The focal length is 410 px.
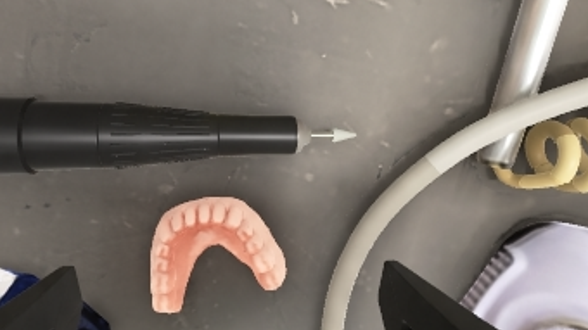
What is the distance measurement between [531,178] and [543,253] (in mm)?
36

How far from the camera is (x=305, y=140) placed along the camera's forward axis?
167mm

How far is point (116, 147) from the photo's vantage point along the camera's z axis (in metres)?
0.143

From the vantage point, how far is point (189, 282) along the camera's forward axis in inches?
7.71

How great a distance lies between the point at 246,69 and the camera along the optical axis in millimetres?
166

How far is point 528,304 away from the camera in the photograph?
196 mm

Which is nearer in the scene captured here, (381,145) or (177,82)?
(177,82)

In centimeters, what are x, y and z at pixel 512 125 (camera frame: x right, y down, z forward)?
(8.4, -1.7, 16.8)

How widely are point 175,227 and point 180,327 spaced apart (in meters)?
0.071

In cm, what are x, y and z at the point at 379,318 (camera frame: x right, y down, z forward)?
(4.2, 7.8, 22.2)

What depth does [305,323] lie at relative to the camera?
0.215 m

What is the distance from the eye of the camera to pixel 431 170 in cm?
17.6

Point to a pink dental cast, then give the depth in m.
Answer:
(177, 223), 0.162 m

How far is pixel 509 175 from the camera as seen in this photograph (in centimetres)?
19.2

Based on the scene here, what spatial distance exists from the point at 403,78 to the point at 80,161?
0.136 m
